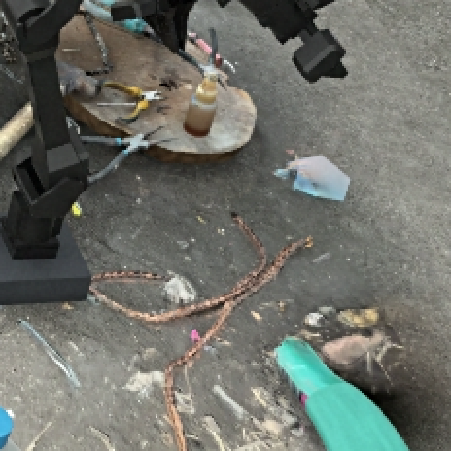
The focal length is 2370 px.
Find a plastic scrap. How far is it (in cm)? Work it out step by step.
Location: (313, 177)
Edge pixels: (289, 161), (346, 190)
Size in pixels = √((346 − 289)² + (190 − 161)²) = 64 px
Actual size ≈ 9.4 cm
Distance from the camera = focal length × actual size ÷ size in pixels = 2370 × 9.4 ÷ 64 = 348.1 cm
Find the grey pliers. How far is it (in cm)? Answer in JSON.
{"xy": [117, 160], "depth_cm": 334.9}
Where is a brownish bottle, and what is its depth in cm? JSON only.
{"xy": [205, 96], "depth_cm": 338.2}
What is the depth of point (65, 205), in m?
3.046
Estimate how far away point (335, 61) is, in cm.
298.8
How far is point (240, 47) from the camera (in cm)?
374.9
